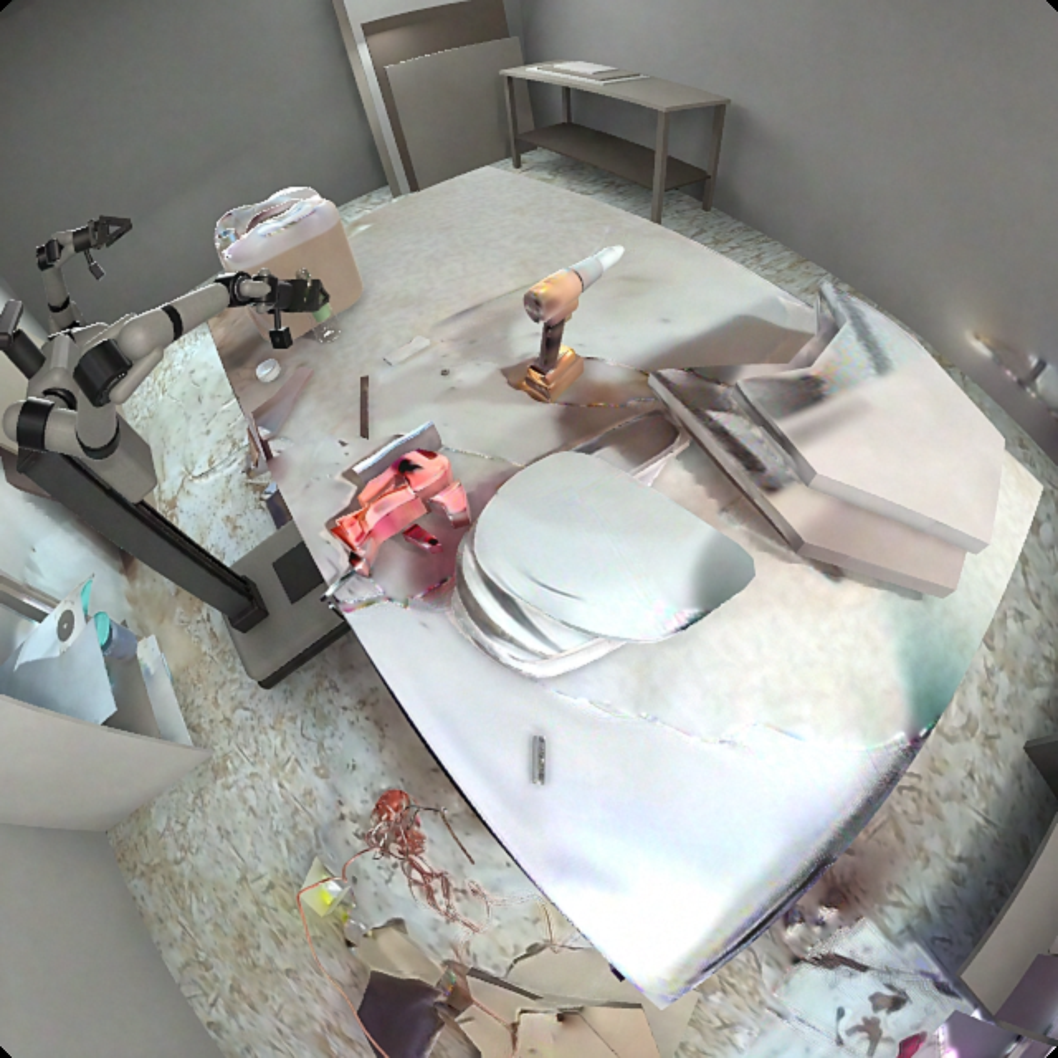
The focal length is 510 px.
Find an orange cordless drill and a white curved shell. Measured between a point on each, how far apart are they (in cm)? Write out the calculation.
Orange cordless drill: at (548, 300), depth ≈ 71.8 cm
White curved shell: at (562, 539), depth ≈ 69.2 cm
Gap in the image plane ≈ 36.1 cm
Depth gap = 71.8 − 69.2 = 2.6 cm
Distance = √(gap in the image plane² + depth gap²) = √(36.1² + 2.6²) = 36.2 cm
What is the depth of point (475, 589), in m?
0.69
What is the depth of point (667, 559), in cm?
66.7
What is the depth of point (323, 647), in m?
1.66
